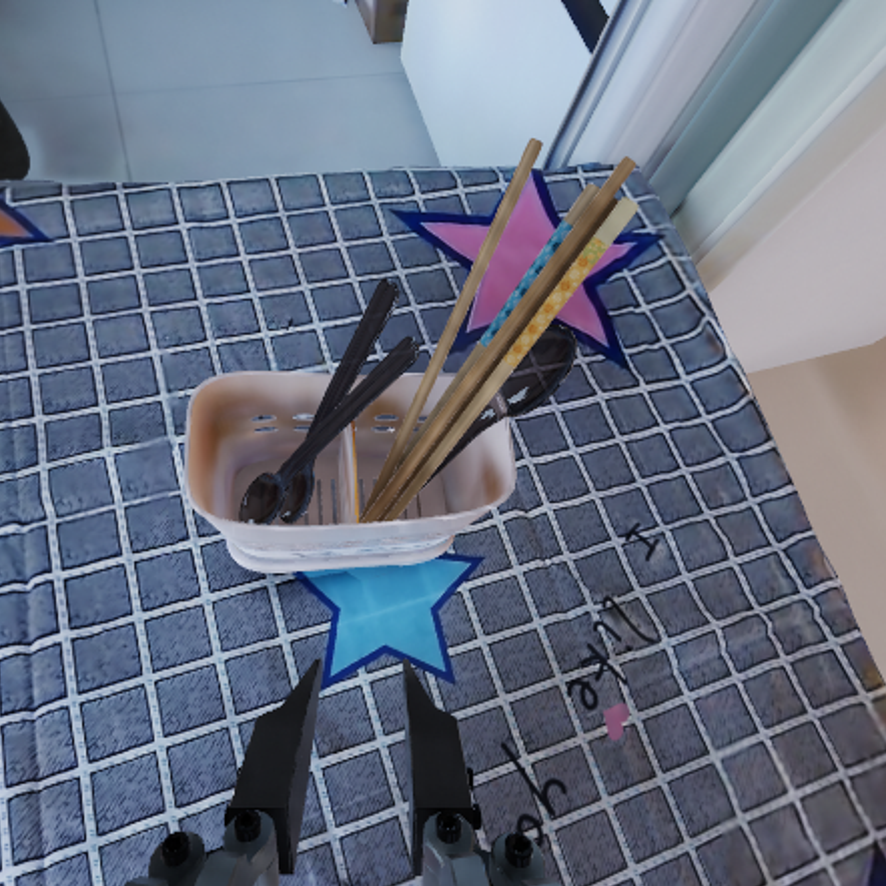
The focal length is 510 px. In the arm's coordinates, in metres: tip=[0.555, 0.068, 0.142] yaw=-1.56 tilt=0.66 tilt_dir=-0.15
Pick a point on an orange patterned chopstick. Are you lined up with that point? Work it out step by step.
Orange patterned chopstick: pixel (554, 299)
Spot straight below the gripper: (337, 662)
Error right in the picture ≈ 0.086 m
Error up in the picture ≈ 0.155 m
Picture right, in the arm's axes = (cos(yaw), sin(yaw)) = (cos(-1.56), sin(-1.56)) = (0.011, -1.000)
Picture up, in the arm's axes = (-sin(yaw), cos(yaw)) = (1.000, 0.011)
Move = error right × picture right + error up × picture up = 0.086 × (0.011, -1.000) + 0.155 × (1.000, 0.011) = (0.156, -0.084) m
Goal = tip + move = (0.555, 0.068) + (0.156, -0.084) = (0.711, -0.016) m
Length of the move = √(0.156² + (-0.084)²) = 0.177 m
Lined up (within 0.02 m)? 0.177 ≥ 0.02, so no
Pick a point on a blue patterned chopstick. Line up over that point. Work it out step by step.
Blue patterned chopstick: pixel (546, 257)
Spot straight below the gripper: (337, 662)
Error right in the picture ≈ 0.083 m
Error up in the picture ≈ 0.176 m
Picture right, in the arm's axes = (cos(yaw), sin(yaw)) = (cos(-1.56), sin(-1.56)) = (0.011, -1.000)
Picture up, in the arm's axes = (-sin(yaw), cos(yaw)) = (1.000, 0.011)
Move = error right × picture right + error up × picture up = 0.083 × (0.011, -1.000) + 0.176 × (1.000, 0.011) = (0.177, -0.081) m
Goal = tip + move = (0.555, 0.068) + (0.177, -0.081) = (0.732, -0.013) m
Length of the move = √(0.177² + (-0.081)²) = 0.195 m
Lined up before moving (within 0.02 m)? 0.195 ≥ 0.02, so no
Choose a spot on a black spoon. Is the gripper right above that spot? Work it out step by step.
Black spoon: pixel (271, 488)
Spot straight below the gripper: (337, 662)
Error right in the picture ≈ -0.048 m
Error up in the picture ≈ 0.108 m
Picture right, in the arm's axes = (cos(yaw), sin(yaw)) = (cos(-1.56), sin(-1.56)) = (0.011, -1.000)
Picture up, in the arm's axes = (-sin(yaw), cos(yaw)) = (1.000, 0.011)
Move = error right × picture right + error up × picture up = -0.048 × (0.011, -1.000) + 0.108 × (1.000, 0.011) = (0.107, 0.049) m
Goal = tip + move = (0.555, 0.068) + (0.107, 0.049) = (0.662, 0.117) m
Length of the move = √(0.107² + 0.049²) = 0.118 m
Lined up (within 0.02 m)? 0.118 ≥ 0.02, so no
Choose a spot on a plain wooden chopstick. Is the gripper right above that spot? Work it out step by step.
Plain wooden chopstick: pixel (526, 159)
Spot straight below the gripper: (337, 662)
Error right in the picture ≈ 0.065 m
Error up in the picture ≈ 0.201 m
Picture right, in the arm's axes = (cos(yaw), sin(yaw)) = (cos(-1.56), sin(-1.56)) = (0.011, -1.000)
Picture up, in the arm's axes = (-sin(yaw), cos(yaw)) = (1.000, 0.011)
Move = error right × picture right + error up × picture up = 0.065 × (0.011, -1.000) + 0.201 × (1.000, 0.011) = (0.202, -0.063) m
Goal = tip + move = (0.555, 0.068) + (0.202, -0.063) = (0.757, 0.005) m
Length of the move = √(0.202² + (-0.063)²) = 0.212 m
Lined up (within 0.02 m)? 0.212 ≥ 0.02, so no
